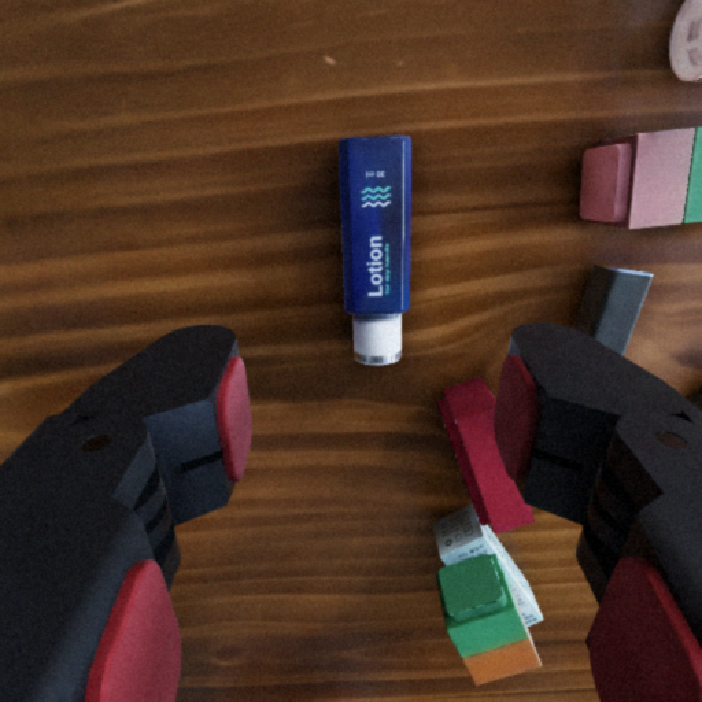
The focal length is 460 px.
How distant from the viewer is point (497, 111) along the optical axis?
0.181 m

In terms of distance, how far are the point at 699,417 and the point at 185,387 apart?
0.126 meters

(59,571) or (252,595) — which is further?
(252,595)

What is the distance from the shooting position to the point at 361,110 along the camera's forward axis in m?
0.181

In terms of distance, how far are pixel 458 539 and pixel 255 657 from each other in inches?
6.27

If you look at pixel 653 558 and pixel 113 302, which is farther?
pixel 113 302

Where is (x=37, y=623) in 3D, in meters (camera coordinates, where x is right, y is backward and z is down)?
(-0.044, -0.065, 0.039)

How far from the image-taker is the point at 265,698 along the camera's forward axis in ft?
0.975

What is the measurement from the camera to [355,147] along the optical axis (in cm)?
16.5

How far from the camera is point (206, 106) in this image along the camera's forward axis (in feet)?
0.594

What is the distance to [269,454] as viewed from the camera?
23.5 cm

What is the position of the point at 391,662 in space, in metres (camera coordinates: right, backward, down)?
(0.025, -0.285, 0.195)

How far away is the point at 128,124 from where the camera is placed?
18.4 cm

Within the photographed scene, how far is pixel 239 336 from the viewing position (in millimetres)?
214

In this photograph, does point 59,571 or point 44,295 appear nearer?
point 59,571

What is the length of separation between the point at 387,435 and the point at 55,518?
0.544ft

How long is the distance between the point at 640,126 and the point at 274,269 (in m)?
0.160
